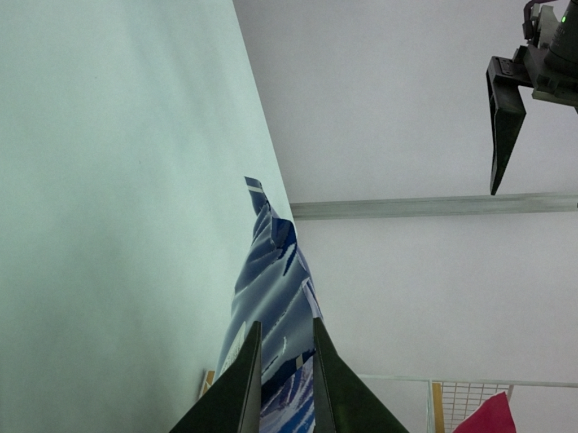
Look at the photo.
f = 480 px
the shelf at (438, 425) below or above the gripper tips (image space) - below
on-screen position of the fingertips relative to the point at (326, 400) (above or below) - above
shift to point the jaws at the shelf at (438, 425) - 14 centimeters to the right; 21 centimeters down
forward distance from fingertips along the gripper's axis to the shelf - 21 centimeters
